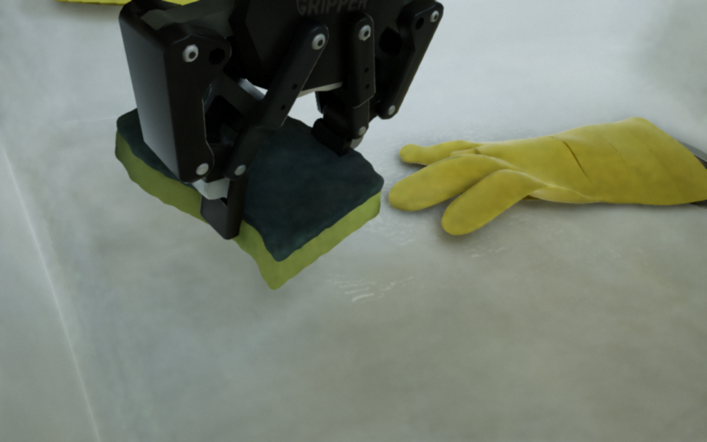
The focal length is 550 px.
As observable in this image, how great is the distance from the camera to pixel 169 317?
29.8 cm

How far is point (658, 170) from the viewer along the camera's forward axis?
0.48m

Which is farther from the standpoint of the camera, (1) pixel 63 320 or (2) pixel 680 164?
(2) pixel 680 164

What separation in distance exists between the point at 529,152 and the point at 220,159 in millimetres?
311

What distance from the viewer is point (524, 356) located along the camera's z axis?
32.4cm

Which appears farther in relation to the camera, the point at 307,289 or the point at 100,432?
the point at 307,289

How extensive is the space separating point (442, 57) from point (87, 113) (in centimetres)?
32.8

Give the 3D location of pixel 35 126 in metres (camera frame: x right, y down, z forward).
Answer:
(-0.208, -0.062, 0.360)

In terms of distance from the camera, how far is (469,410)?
0.955 feet

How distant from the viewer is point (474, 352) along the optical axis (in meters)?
0.32

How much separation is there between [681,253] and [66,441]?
42.9 cm

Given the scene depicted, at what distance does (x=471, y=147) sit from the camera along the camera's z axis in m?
0.45

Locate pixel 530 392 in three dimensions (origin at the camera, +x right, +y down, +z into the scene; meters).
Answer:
(0.099, 0.096, 0.307)

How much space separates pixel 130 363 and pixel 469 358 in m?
0.18

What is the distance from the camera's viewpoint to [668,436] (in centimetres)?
30.2

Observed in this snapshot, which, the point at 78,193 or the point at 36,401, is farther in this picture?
the point at 78,193

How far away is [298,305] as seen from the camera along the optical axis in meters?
0.32
